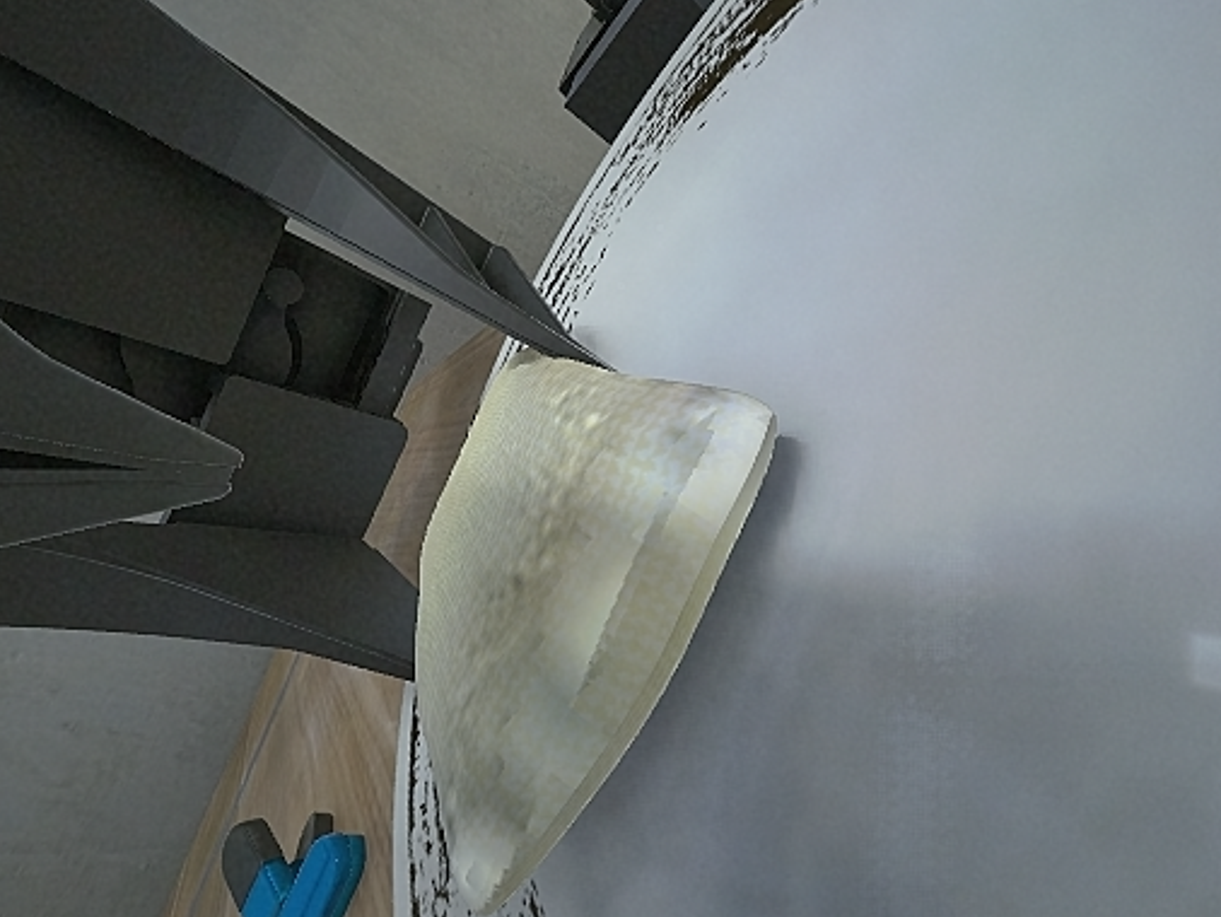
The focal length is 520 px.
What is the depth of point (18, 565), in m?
0.101
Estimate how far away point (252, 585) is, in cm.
11.7
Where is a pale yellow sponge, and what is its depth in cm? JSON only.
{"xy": [606, 474], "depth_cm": 8.1}
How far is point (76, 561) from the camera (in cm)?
10.4
